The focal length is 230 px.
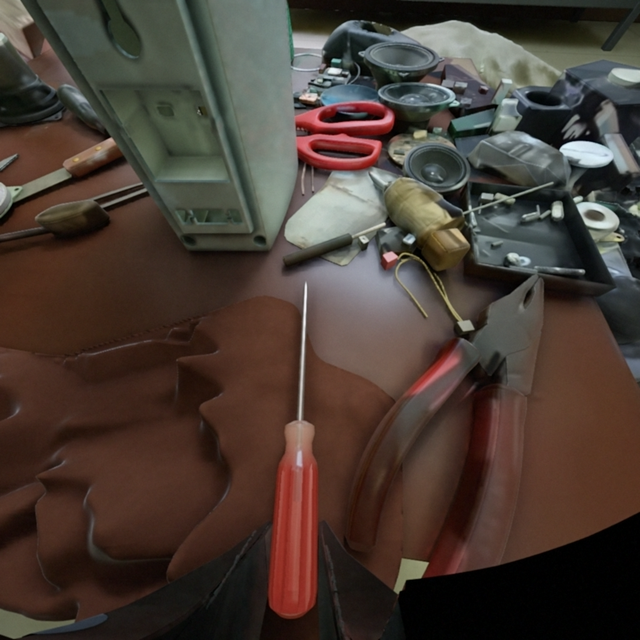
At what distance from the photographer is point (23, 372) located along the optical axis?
0.443 feet

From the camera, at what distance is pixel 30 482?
0.373 ft

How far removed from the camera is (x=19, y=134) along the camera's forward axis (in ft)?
0.86

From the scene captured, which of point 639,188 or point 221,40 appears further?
point 639,188

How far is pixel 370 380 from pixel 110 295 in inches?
7.47

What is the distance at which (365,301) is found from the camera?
0.543ft

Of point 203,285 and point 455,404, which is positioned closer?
point 455,404

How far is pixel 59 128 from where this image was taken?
269mm

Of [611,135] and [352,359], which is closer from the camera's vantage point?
[352,359]

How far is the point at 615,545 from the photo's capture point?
1.0 centimetres

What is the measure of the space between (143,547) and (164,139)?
0.20 m

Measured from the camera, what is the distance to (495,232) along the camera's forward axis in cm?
19.4

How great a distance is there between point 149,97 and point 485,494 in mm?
244

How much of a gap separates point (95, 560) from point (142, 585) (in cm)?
2.2

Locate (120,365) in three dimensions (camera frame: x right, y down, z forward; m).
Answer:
(-0.118, 0.027, 0.139)

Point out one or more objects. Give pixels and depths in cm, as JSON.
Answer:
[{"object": "red screwdriver", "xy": [289, 602], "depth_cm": 7.5}, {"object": "wooden handled knife", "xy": [89, 159], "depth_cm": 22.1}, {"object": "clear plastic container", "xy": [521, 150], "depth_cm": 21.6}, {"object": "dark handled screwdriver", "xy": [322, 249], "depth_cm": 17.5}, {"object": "red handled pliers", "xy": [475, 523], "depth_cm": 9.4}, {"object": "dark green block", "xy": [464, 125], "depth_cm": 25.6}]

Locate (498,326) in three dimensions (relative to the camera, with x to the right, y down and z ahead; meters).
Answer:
(0.108, 0.004, 0.141)

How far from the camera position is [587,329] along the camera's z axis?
15.6 cm
